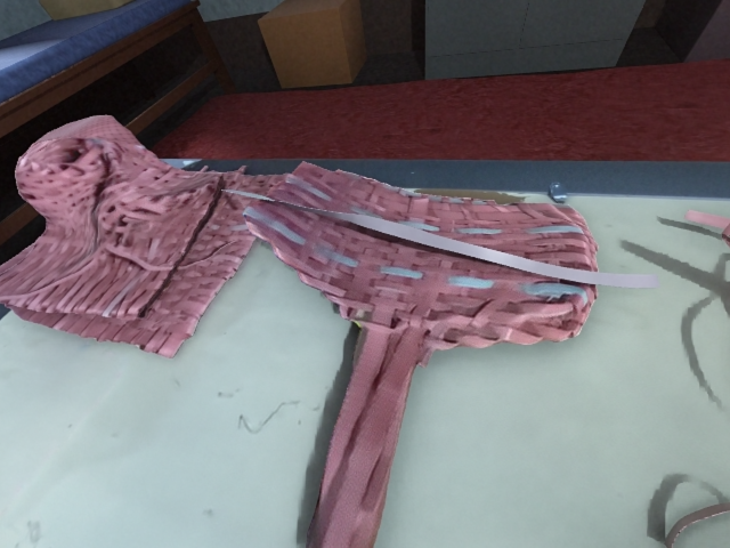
Query: Range to the grey strip at [476, 249] in centimeters?
Result: 15.1
Query: Range to pixel [626, 106] in centimeters?
Result: 114.5
Query: Range to pixel [1, 436] in centimeters?
Result: 17.2
Query: Range to pixel [512, 131] in centimeters?
Result: 117.1
Query: Range to pixel [633, 183] in centimeters?
Result: 20.5
Query: Range to pixel [186, 467] in centimeters?
Result: 14.6
Query: Compute the depth of pixel [215, 459] in camera coordinates. (Unit: centimeters)
Result: 14.6
